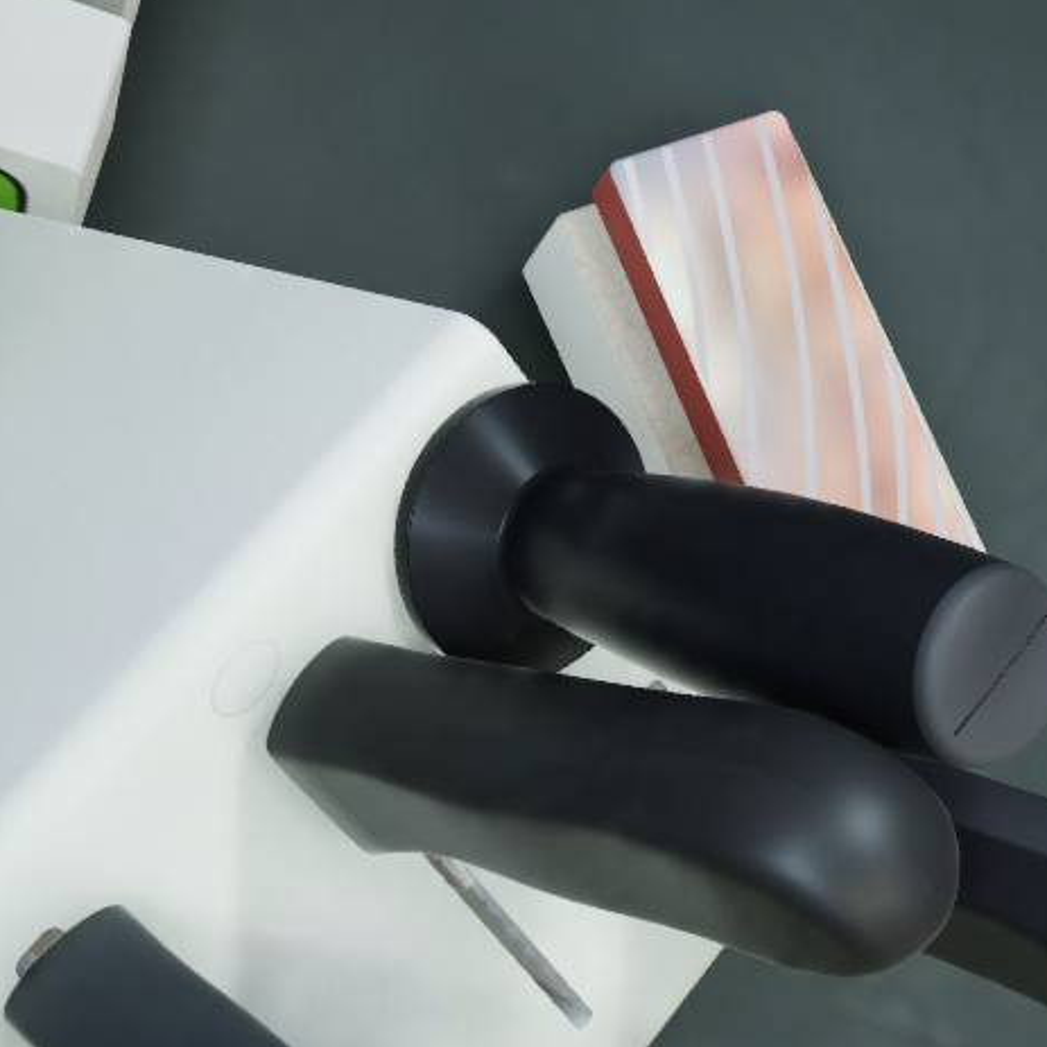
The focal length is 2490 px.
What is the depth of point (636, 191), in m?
0.32
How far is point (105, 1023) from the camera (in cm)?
17.1
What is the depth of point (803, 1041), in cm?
33.6
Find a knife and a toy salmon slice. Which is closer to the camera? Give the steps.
Knife: pixel (665, 790), depth ≈ 16.0 cm
Toy salmon slice: pixel (751, 331), depth ≈ 31.9 cm
Compare the depths: 16.0 < 31.9
Answer: knife
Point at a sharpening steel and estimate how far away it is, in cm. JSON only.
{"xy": [810, 600], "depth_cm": 16.7}
